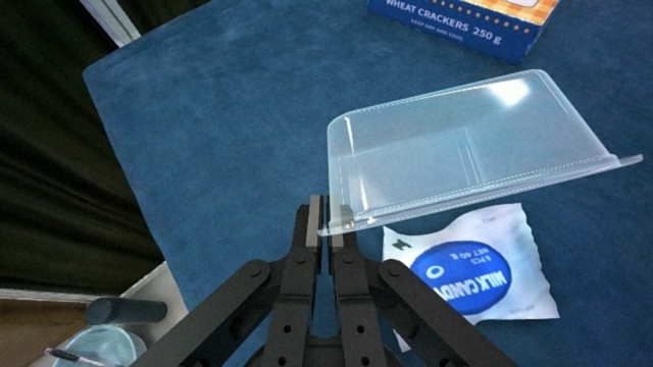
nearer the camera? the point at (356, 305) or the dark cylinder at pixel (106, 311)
point at (356, 305)
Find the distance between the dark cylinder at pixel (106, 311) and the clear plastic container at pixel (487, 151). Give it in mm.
902
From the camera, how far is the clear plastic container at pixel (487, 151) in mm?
117
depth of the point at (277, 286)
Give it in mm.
108
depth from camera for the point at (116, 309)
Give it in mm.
697
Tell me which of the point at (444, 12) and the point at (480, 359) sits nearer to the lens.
point at (480, 359)
